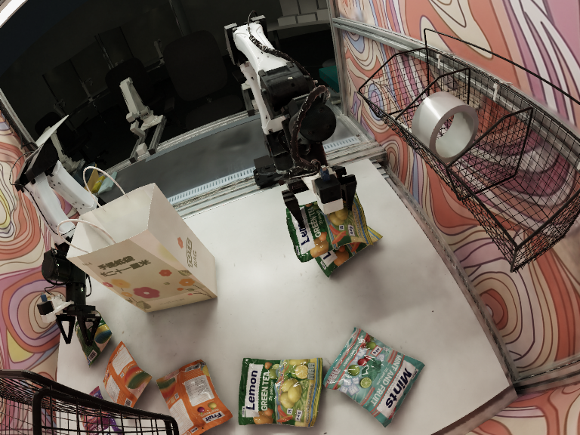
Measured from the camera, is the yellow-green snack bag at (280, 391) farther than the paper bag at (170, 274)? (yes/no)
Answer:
no
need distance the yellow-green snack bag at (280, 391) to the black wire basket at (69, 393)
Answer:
distance from the yellow-green snack bag at (280, 391) to the black wire basket at (69, 393) is roughly 397 millimetres
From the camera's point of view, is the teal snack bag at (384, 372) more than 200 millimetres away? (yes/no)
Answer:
yes
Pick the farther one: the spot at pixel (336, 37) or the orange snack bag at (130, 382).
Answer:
In terms of distance to the camera, between the spot at pixel (336, 37) and the orange snack bag at (130, 382) the larger belongs to the spot at pixel (336, 37).
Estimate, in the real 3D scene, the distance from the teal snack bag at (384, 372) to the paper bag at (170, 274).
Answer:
distance from the teal snack bag at (384, 372) to the paper bag at (170, 274) is roughly 416 millimetres
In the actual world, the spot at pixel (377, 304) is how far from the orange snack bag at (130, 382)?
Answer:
From the spot at pixel (377, 304) to the orange snack bag at (130, 382) it is 548 millimetres.
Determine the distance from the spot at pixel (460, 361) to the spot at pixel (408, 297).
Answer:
The direct distance between the spot at pixel (460, 361) and the spot at pixel (408, 297) works out to 171 millimetres.
